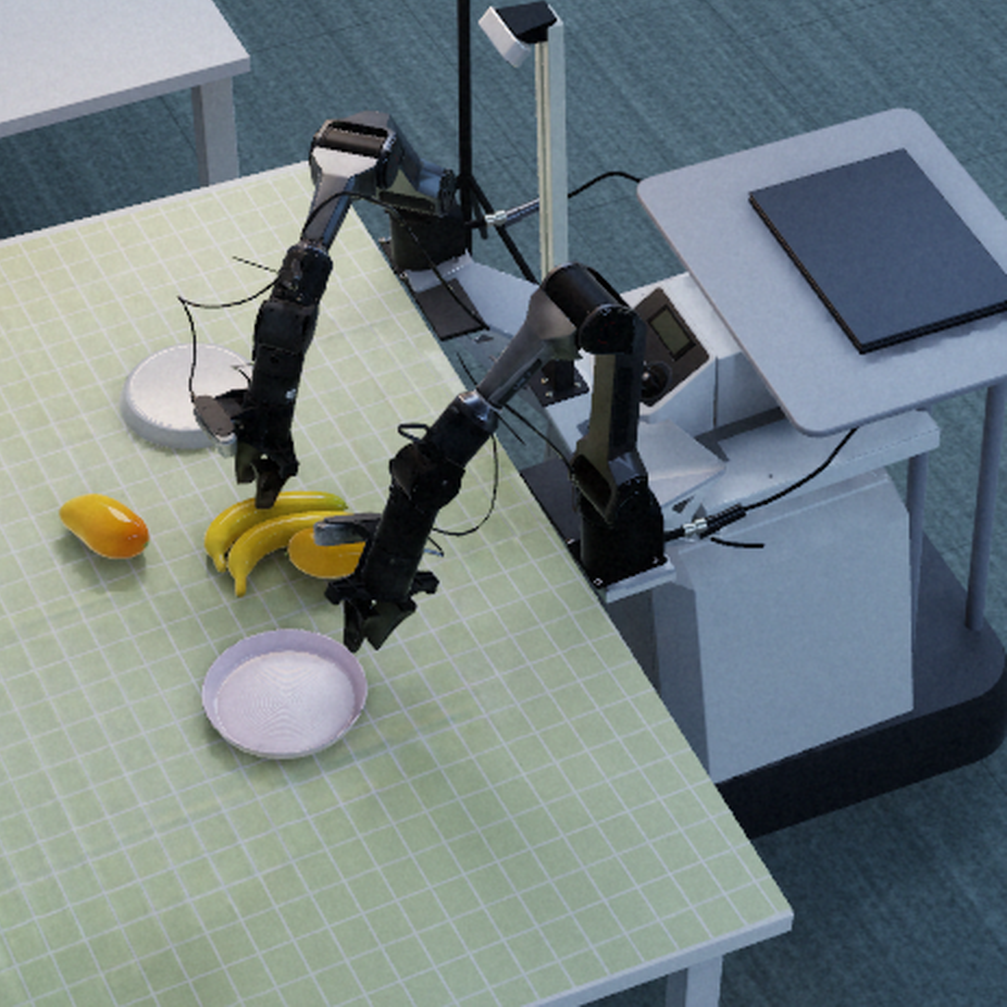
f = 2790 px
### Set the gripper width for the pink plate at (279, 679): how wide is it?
about 0.18 m

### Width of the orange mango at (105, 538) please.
about 0.06 m

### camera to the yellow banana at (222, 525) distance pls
about 3.29 m

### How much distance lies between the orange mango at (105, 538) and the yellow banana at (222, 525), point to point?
about 0.14 m

